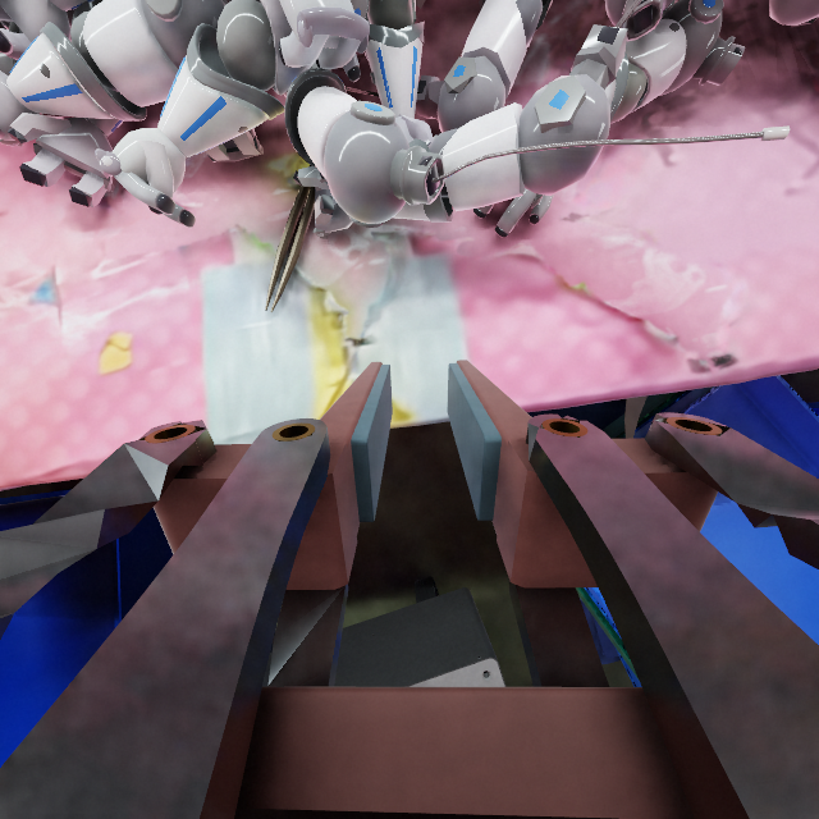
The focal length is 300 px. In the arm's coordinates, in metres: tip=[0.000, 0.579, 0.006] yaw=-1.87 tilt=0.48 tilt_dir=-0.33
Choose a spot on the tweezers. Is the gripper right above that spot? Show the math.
Tweezers: at (305, 220)
Spot straight below the gripper: (416, 405)
Offset right in the image ≈ -0.062 m
Offset up in the image ≈ 0.105 m
Image right, in the arm's axes = (cos(yaw), sin(yaw)) = (cos(-1.87), sin(-1.87)) = (-0.295, -0.956)
Image up, in the arm's axes = (-sin(yaw), cos(yaw)) = (0.956, -0.295)
Move = offset right × image right + offset up × image up = -0.062 × (-0.295, -0.956) + 0.105 × (0.956, -0.295) = (0.119, 0.028) m
Target = tip + move = (0.000, 0.579) + (0.119, 0.028) = (0.119, 0.607) m
Distance to move = √(0.119² + 0.028²) = 0.122 m
Lined up (within 0.02 m)? 0.122 ≥ 0.02, so no
